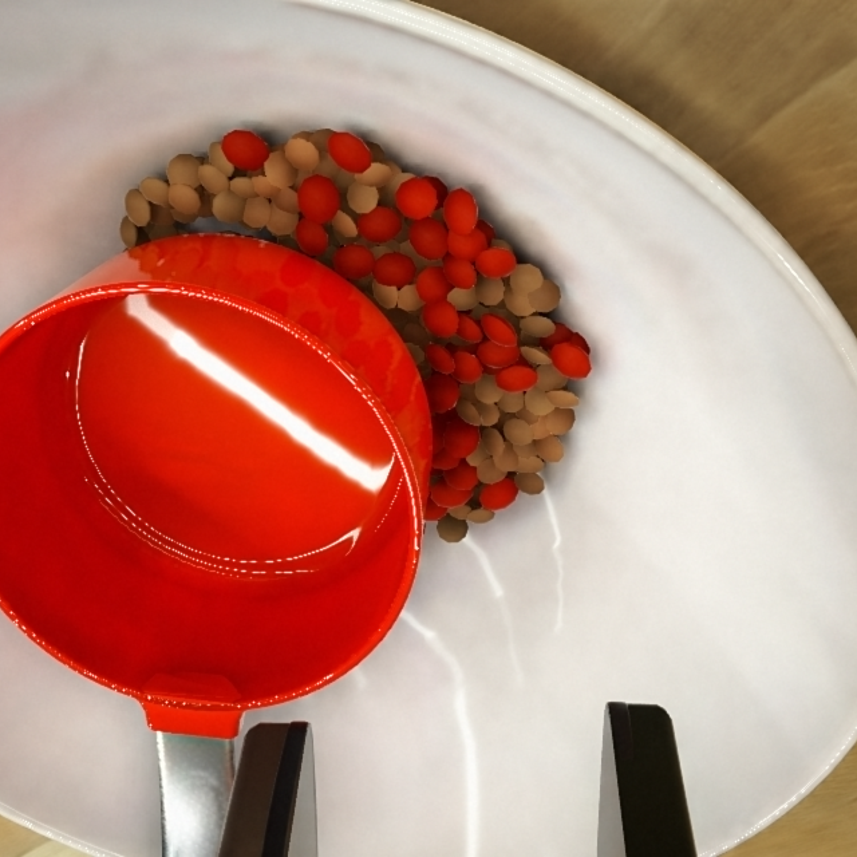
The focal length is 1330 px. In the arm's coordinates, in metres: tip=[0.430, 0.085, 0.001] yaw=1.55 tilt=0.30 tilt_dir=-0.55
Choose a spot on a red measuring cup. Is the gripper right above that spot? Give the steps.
Red measuring cup: pixel (111, 485)
Where the gripper would land: (546, 255)
Gap right in the image ≈ -0.074 m
Gap up in the image ≈ -0.047 m
Image right, in the arm's axes = (cos(yaw), sin(yaw)) = (cos(1.55), sin(1.55)) = (0.021, 1.000)
Image up, in the arm's axes = (-sin(yaw), cos(yaw)) = (-1.000, 0.021)
Move = gap right * image right + gap up * image up = -0.074 * (0.021, 1.000) + (-0.047) * (-1.000, 0.021) = (0.045, -0.075) m
New position = tip + move = (0.430, 0.085) + (0.045, -0.075) = (0.475, 0.010) m
Distance to move = sqrt(0.045^2 + (-0.075)^2) = 0.087 m
Lined up (within 0.02 m)? 0.087 >= 0.02, so no
